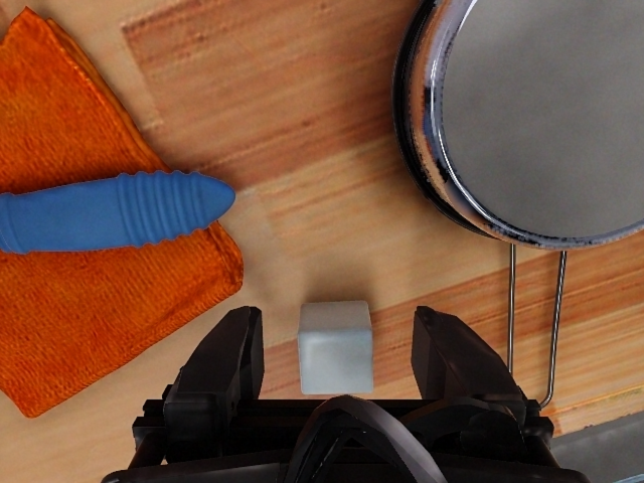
[request] Would you say the spot at pixel (633, 279) is less than 20 centimetres from the gripper's fingertips?
1) No 2) Yes
[reply] 2
[request] What's the planar correction from the current tool axis to the spot at pixel (532, 296)?
1) 7.3 centimetres left, 0.6 centimetres up 2) 7.3 centimetres right, 0.6 centimetres up
[reply] 2
[request] which direction should the robot hand go, and how much, to face the spot at pixel (73, 422) straight on
1) 10.7 centimetres right, 5.0 centimetres down 2) 10.7 centimetres right, 5.0 centimetres up 3) 10.7 centimetres left, 5.0 centimetres up 4) 10.7 centimetres left, 5.0 centimetres down
[reply] 4
[request] In the direction the fingers point, how far is the spot at pixel (532, 296) ahead of the jaws?
[reply] 1.9 centimetres
[request] How much approach distance remains between the fingertips and the spot at pixel (73, 422)?
[reply] 1.8 centimetres
